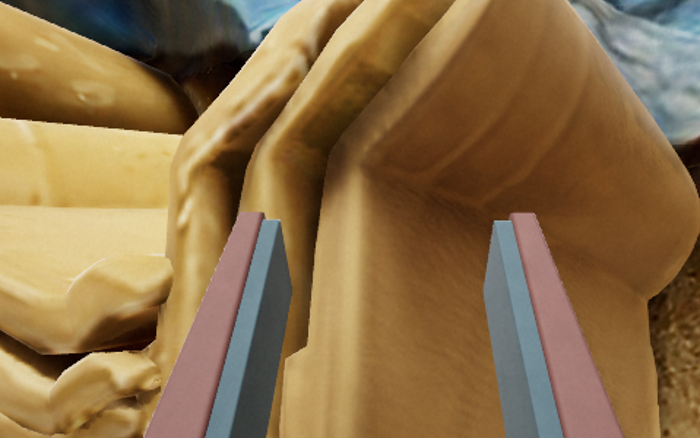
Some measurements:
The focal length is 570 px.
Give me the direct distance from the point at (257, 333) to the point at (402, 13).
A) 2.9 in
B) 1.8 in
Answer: A) 2.9 in
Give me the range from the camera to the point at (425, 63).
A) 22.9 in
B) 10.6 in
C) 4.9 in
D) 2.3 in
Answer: C) 4.9 in
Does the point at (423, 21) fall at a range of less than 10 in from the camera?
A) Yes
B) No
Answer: A) Yes
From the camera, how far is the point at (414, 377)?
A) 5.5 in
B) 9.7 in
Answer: A) 5.5 in
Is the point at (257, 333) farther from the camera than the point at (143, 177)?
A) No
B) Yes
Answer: A) No
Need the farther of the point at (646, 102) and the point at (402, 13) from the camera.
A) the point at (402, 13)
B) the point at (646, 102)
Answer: B) the point at (646, 102)
